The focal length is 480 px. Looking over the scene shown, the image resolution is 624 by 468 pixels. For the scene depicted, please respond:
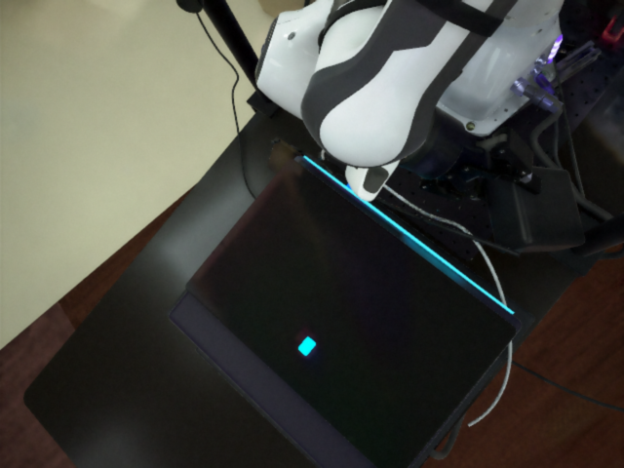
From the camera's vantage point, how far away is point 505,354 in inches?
26.16

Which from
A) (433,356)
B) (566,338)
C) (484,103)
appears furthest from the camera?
(566,338)

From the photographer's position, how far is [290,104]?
1.534 ft

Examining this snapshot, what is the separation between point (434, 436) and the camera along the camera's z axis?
582 millimetres

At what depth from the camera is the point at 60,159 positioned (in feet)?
6.306

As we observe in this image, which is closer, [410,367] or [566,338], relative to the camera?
[410,367]

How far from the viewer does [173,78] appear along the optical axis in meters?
1.888

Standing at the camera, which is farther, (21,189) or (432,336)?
(21,189)

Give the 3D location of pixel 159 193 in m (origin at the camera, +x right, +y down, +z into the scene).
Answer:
(-0.575, -0.153, 1.809)

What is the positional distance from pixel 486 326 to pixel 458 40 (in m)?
0.390

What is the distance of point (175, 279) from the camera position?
86.7cm

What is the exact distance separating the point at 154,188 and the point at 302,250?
4.347ft

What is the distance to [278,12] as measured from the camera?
69.31 inches

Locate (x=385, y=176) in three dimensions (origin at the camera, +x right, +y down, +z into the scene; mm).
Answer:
(79, -61, 514)

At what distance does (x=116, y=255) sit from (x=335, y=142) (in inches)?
64.02

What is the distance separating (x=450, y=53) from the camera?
297 millimetres

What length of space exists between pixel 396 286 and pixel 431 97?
0.326 meters
